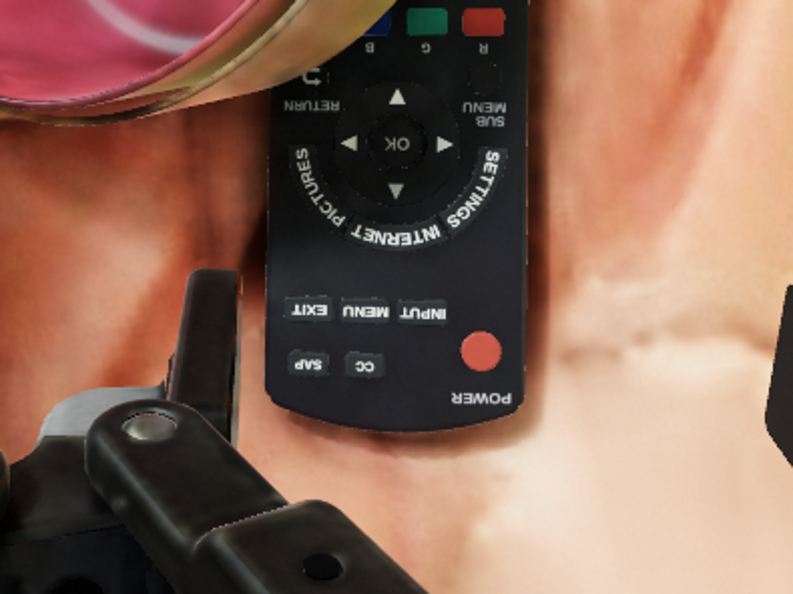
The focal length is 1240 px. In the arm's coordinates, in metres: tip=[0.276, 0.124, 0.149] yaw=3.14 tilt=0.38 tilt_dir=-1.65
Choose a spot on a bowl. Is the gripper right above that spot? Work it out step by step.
Bowl: at (288, 47)
Where the gripper would land: (419, 291)
Gap right in the picture ≈ -0.028 m
Gap up in the picture ≈ 0.040 m
Picture right, in the arm's axes = (cos(yaw), sin(yaw)) = (cos(3.14), sin(3.14)) = (-1.000, 0.002)
Picture up, in the arm's axes = (-sin(yaw), cos(yaw)) = (-0.002, -1.000)
Move = gap right × picture right + gap up × picture up = -0.028 × (-1.000, 0.002) + 0.040 × (-0.002, -1.000) = (0.028, -0.040) m
New position = tip + move = (0.276, 0.124) + (0.028, -0.040) = (0.304, 0.084) m
Distance to move = √(0.028² + (-0.040)²) = 0.049 m
Lined up (within 0.02 m)? 0.049 ≥ 0.02, so no
